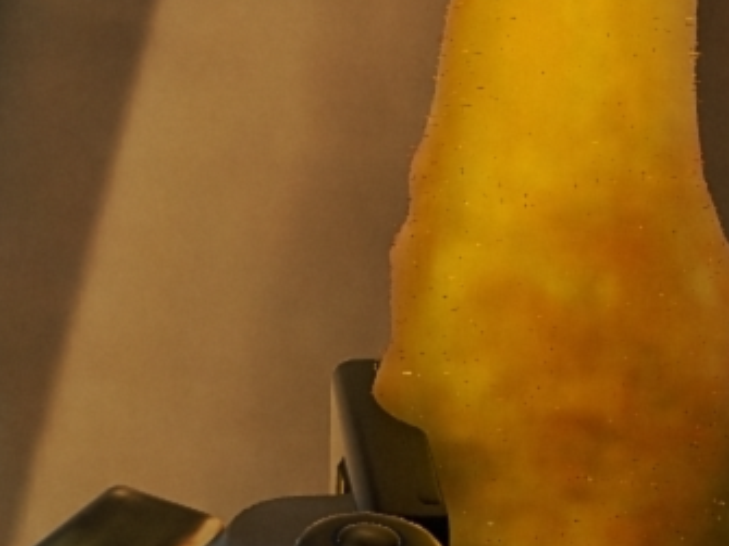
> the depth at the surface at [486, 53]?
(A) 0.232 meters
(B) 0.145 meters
(B)
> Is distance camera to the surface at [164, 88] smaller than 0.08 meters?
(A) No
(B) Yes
(A)
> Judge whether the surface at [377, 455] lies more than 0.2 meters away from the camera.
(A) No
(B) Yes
(A)
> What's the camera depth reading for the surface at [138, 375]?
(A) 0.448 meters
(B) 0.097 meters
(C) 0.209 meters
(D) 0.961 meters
(C)
